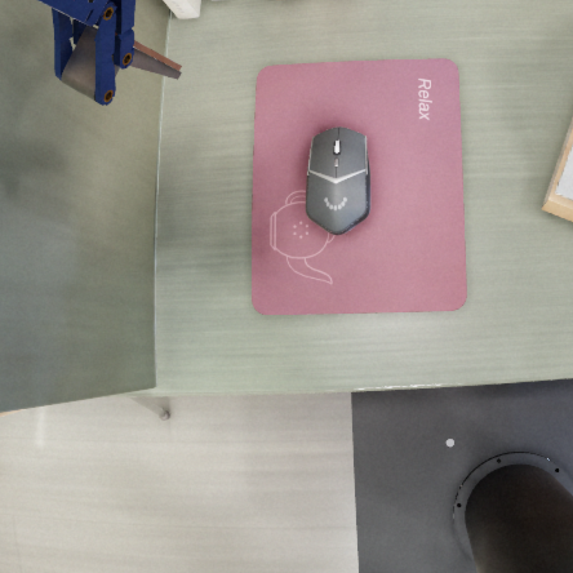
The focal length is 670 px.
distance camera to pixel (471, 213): 24.9 in
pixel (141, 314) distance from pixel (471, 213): 13.4 in
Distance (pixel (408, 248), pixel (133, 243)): 10.5 in
